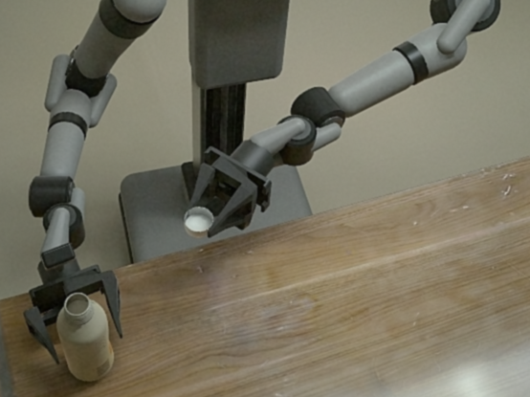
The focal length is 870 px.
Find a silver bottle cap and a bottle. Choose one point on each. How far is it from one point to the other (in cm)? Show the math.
Silver bottle cap: at (199, 219), depth ≈ 116.7 cm
Bottle: at (88, 341), depth ≈ 114.4 cm
Gap across the image ≈ 21.3 cm
Depth gap = 116.7 − 114.4 = 2.3 cm
Total distance = √(gap across the image² + depth gap²) = √(21.3² + 2.3²) = 21.4 cm
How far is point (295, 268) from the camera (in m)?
1.37
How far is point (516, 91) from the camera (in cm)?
274.4
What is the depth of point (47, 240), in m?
1.25
